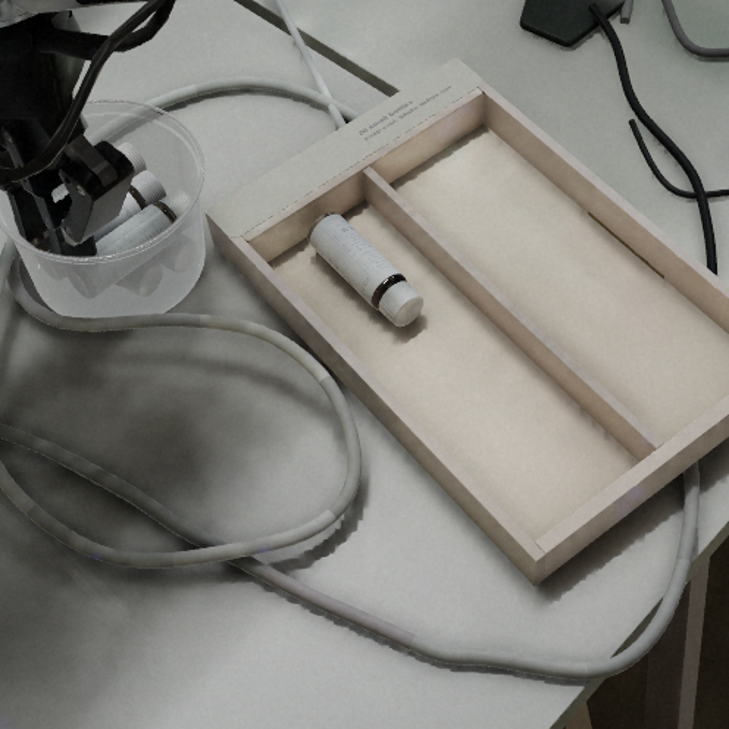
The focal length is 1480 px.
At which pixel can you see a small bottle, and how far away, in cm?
(349, 253), 80.8 cm

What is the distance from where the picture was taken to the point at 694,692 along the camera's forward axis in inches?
51.47

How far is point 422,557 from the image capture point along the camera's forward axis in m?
0.732

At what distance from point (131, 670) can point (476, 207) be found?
0.330 m

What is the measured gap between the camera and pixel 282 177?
840 millimetres

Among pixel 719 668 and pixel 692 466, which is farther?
pixel 719 668

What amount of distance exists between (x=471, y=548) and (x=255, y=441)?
0.418 feet

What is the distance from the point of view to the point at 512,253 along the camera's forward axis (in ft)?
2.728

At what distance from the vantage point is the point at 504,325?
2.607 ft

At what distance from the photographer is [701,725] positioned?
1.429 meters

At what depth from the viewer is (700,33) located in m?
0.946

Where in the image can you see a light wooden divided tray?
(493, 401)

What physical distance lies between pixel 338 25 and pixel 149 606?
42.3cm

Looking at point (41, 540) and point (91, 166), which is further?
point (41, 540)

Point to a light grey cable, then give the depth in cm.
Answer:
[684,569], 71.5 cm

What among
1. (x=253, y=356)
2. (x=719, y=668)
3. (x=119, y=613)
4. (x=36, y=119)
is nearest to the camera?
(x=36, y=119)

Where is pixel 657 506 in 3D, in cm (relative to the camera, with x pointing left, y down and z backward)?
(-14.7, 7.1, -74.6)

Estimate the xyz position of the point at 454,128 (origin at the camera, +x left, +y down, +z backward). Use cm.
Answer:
(-5.4, -14.0, -87.2)

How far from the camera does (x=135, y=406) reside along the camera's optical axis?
0.787m

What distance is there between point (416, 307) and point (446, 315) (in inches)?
0.81
